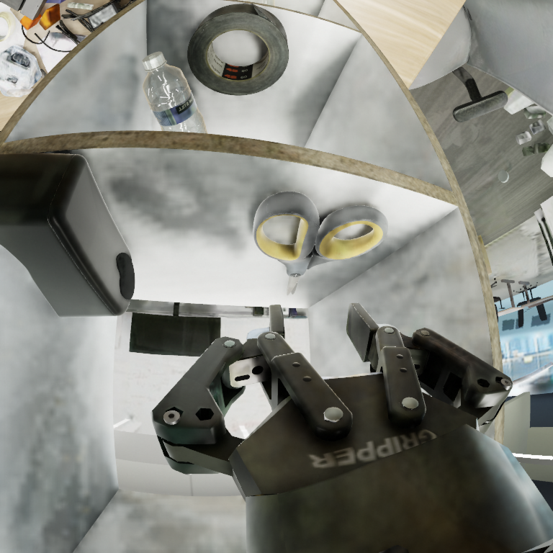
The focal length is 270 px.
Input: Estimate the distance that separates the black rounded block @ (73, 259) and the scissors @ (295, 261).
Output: 15.1 centimeters.
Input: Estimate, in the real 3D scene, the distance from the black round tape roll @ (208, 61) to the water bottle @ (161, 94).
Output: 7.7 centimeters.
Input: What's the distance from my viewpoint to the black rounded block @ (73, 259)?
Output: 10.7 centimeters.
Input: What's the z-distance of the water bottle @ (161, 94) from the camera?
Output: 28.2 centimeters.
